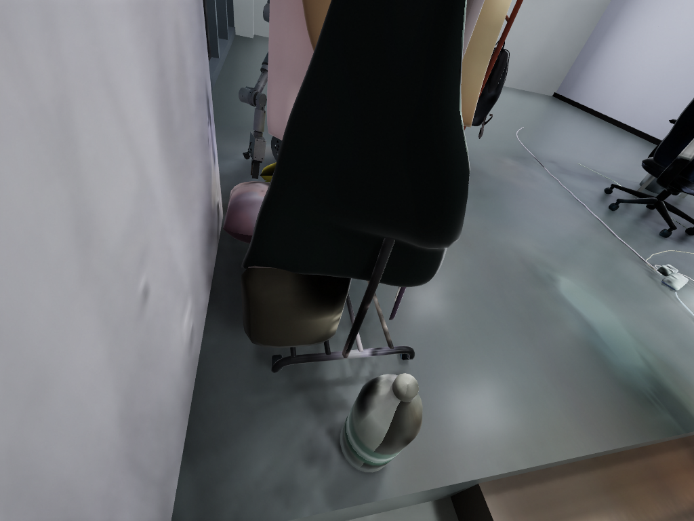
From the viewpoint of this photo, the metal clothes rack at (368, 296) is 26.8 in away.
The estimated depth of the bottle at (389, 425) from the camera is 23.7 in.
Of point (236, 108) and point (388, 375), the more distant from the viewpoint is point (236, 108).
In this image, the depth of the red-brown wooden coat rack at (511, 17) is roughly 68.2 in.
